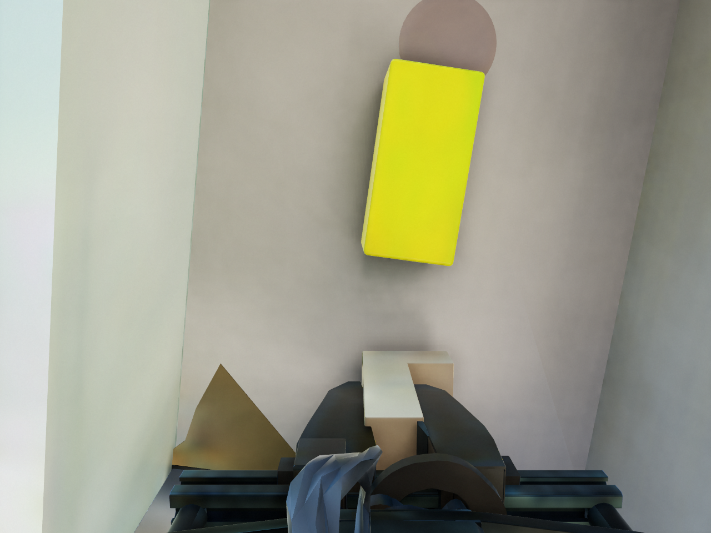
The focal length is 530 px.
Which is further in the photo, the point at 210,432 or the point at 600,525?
the point at 210,432

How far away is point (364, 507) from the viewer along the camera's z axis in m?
0.08

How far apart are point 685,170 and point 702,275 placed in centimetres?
3.6

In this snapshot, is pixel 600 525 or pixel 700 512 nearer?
pixel 600 525

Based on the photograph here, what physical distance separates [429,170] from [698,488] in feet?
0.39

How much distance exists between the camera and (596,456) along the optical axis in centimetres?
20.1

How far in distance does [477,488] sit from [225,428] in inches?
4.86

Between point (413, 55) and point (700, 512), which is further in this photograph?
point (413, 55)

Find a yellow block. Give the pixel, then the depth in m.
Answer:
(405, 166), 0.161 m

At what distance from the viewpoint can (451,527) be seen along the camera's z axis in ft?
0.31

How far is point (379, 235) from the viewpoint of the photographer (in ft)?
0.54

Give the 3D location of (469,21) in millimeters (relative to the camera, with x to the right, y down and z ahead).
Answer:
(39, -84, 182)

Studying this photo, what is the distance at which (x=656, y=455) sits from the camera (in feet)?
0.55

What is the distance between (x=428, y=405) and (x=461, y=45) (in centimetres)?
12.2

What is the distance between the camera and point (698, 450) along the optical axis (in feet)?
0.49

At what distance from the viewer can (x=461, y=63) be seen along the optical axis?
0.18 meters

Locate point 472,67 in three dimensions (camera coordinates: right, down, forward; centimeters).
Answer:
(4.1, -7.0, 18.4)

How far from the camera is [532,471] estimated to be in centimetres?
12.5
